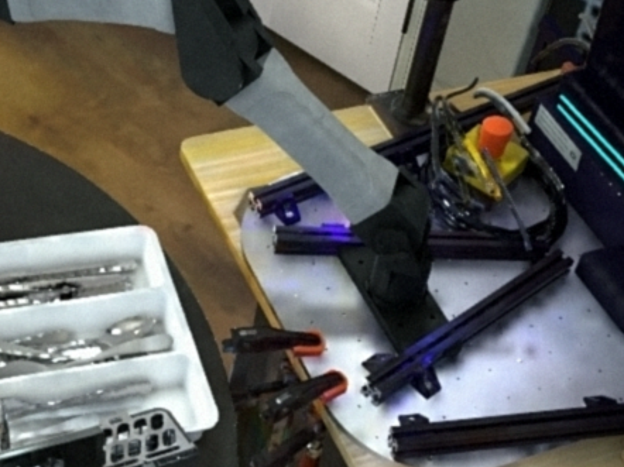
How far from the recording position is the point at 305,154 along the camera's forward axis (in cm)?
127.9

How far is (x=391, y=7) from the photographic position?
278.1 cm

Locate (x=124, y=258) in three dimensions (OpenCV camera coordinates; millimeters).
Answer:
(-213, 29, 1412)

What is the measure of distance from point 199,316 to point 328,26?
65.86 inches

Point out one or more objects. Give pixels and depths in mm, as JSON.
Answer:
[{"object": "spoon", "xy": [14, 370], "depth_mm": 1272}, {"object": "black box", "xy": [606, 267], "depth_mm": 1467}]

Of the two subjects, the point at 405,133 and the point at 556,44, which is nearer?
the point at 405,133

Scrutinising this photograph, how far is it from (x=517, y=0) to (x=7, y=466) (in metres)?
1.867

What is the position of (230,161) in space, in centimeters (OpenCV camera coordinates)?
(-10.3, -9.1, 156.3)

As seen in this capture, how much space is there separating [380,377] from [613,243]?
389 millimetres

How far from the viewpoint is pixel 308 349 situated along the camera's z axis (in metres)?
1.337

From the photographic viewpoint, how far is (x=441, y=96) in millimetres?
1652

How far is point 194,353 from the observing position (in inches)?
50.46

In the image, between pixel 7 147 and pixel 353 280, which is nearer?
pixel 353 280

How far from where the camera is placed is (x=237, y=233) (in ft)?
4.839

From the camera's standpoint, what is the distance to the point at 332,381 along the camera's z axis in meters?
1.301

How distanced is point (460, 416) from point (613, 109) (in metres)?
0.466

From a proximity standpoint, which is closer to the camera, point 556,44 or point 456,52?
point 556,44

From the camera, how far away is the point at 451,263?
1479 mm
